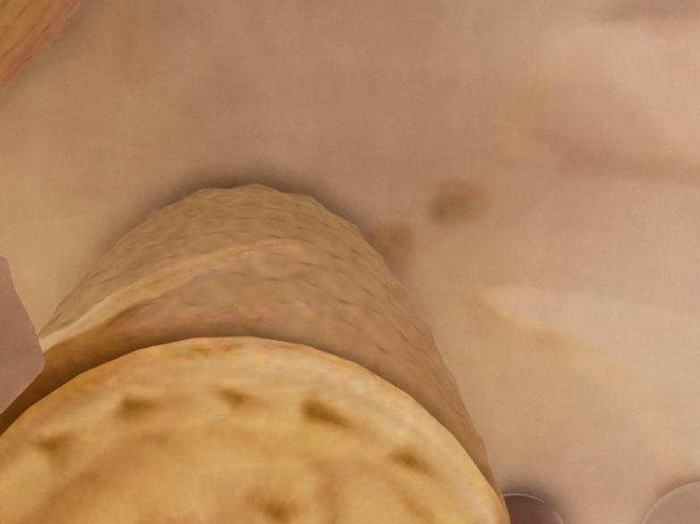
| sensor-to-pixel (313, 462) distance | 102 mm. |
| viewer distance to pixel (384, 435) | 101 mm. |
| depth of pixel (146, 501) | 102 mm. |
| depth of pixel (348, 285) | 139 mm. |
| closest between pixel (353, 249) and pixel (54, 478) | Pixel (54, 478). |
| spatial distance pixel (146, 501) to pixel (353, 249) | 73 mm. |
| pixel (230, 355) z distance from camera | 99 mm. |
